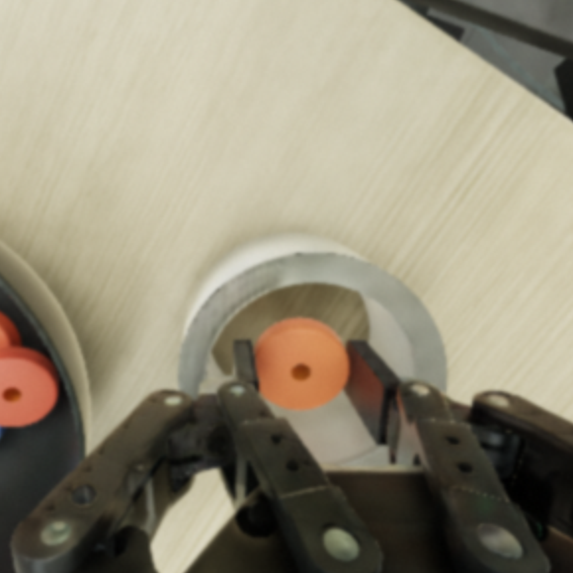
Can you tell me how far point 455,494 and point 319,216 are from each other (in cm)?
12.7

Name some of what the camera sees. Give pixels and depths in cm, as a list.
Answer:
- orange disc [279, 356]: 16.1 cm
- red disc [24, 382]: 16.2 cm

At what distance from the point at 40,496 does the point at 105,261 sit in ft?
0.35

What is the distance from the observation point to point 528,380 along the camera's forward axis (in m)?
0.23

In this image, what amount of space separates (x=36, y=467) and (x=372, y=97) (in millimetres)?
218

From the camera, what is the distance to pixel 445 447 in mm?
99

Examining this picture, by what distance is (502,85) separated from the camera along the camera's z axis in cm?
18.9

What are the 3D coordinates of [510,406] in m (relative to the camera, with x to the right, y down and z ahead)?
(0.057, 0.032, 0.127)

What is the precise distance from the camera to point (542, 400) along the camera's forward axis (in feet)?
0.77

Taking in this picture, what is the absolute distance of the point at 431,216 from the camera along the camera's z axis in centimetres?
19.9

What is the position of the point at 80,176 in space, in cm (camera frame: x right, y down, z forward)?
(-8.8, -4.6, 16.7)

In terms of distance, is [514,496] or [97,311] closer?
[514,496]

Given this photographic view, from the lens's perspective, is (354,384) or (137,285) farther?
(137,285)

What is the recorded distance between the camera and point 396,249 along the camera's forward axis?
200 millimetres

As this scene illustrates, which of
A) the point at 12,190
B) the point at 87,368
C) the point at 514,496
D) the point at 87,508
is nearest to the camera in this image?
the point at 87,508

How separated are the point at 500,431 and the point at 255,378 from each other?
6.6 centimetres

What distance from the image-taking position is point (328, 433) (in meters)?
0.19

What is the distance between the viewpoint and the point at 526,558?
7.3cm
